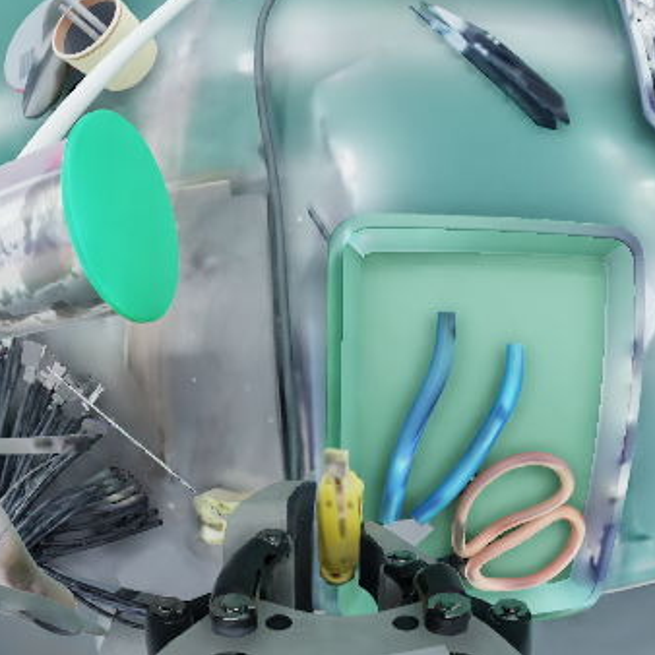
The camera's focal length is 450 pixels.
camera range to point (229,181) (millimeters) = 230
the metallic cylinder at (70,243) depth (millimeters) = 90
depth at the blue handled pliers at (429,398) (millimeters) = 211
point (481,227) vs point (219,607) depth delta (millimeters) = 121
real distance the metallic cylinder at (70,243) to the orange handled scissors at (485,553) (millimeters) = 240
